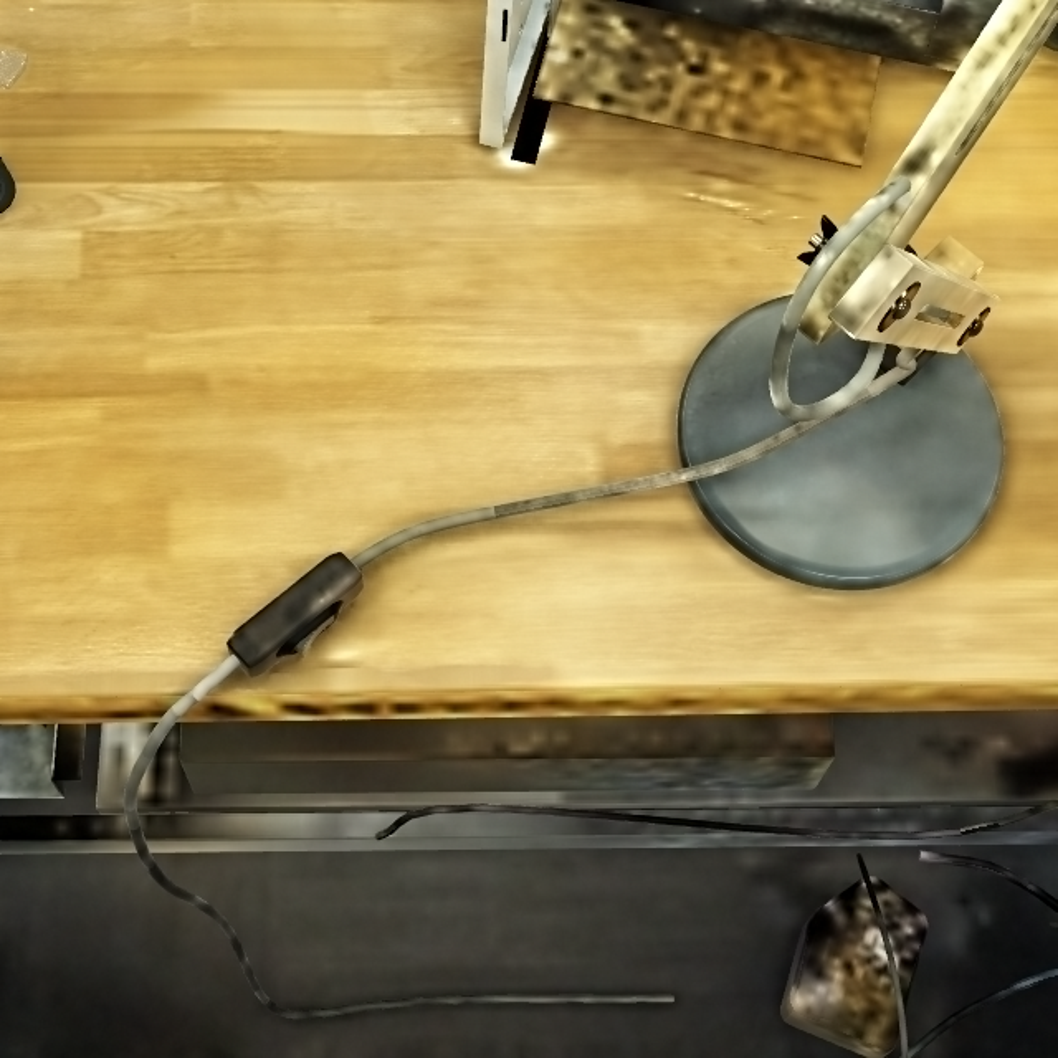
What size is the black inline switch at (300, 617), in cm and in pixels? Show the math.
Actual size ~ 6.6 cm
Edges: (239, 667), (360, 570)
Size in the image = sqrt((360 - 239)**2 + (667 - 570)**2) = 155 px
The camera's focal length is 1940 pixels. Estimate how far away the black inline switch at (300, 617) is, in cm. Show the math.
Distance from the camera = focal length * actual size / size in the image = 1940 * 6.6 / 155 = 82.6 cm
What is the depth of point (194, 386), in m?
0.902
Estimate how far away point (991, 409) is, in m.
0.903
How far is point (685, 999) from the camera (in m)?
1.532
